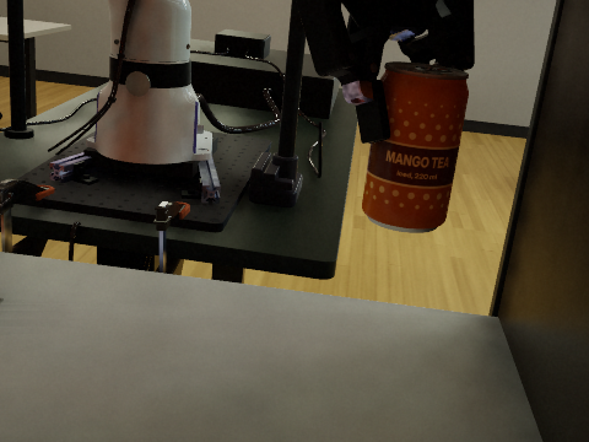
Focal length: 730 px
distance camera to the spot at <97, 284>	0.803 meters
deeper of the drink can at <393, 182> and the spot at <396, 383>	The spot at <396, 383>
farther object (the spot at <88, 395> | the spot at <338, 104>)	The spot at <338, 104>
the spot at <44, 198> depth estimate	0.960 meters
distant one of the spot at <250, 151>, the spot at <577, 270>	The spot at <250, 151>
